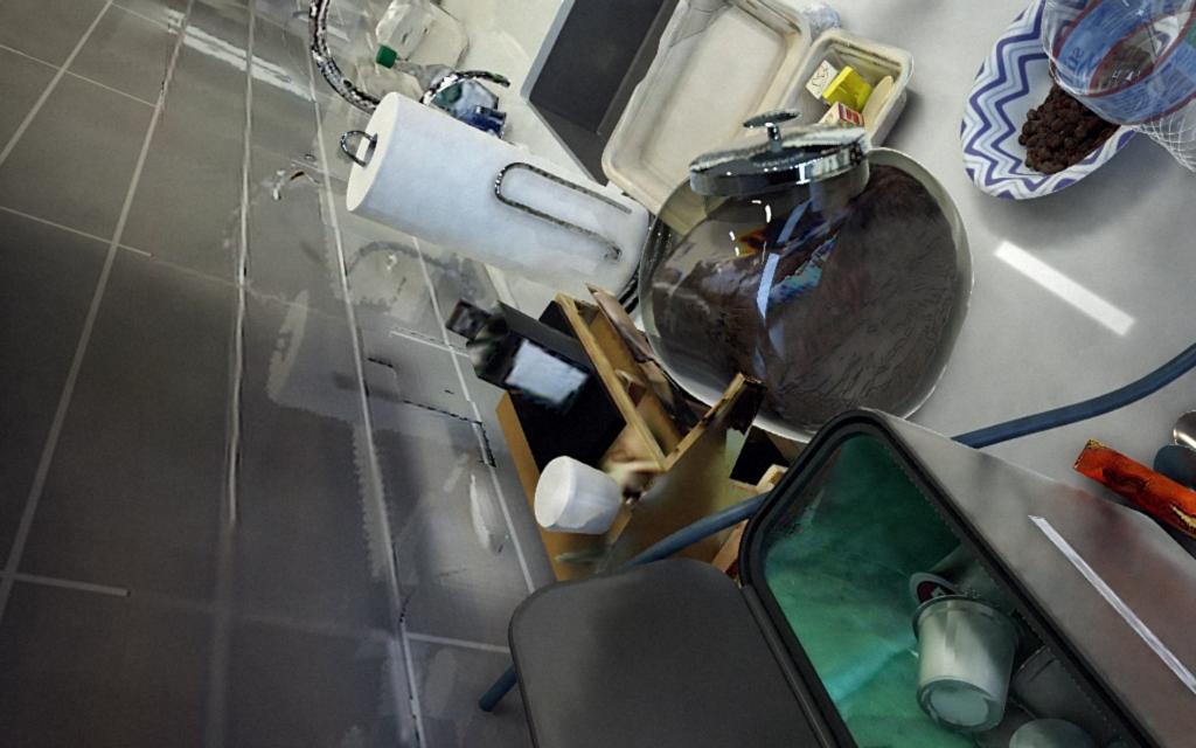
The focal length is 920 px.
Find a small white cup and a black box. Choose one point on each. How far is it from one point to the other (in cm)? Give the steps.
Small white cup: pixel (592, 508), depth ≈ 58.8 cm
Black box: pixel (500, 353), depth ≈ 62.2 cm
Offset in the image plane ≈ 11.8 cm
Depth offset = 62.2 − 58.8 = 3.4 cm
Straight-line distance = √(offset in the image plane² + depth offset²) = √(11.8² + 3.4²) = 12.3 cm
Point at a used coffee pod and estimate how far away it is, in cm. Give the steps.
Position in the image: (947, 671)
Opposite edges: (968, 596), (968, 731)
Size in pixels = 731 − 596 = 135 px
Actual size ≈ 5.8 cm
Distance from the camera = focal length × actual size ÷ size in pixels = 920 × 5.8 ÷ 135 = 39.5 cm
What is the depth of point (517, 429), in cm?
76.5
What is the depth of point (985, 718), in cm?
39.7
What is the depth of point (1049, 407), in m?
0.58
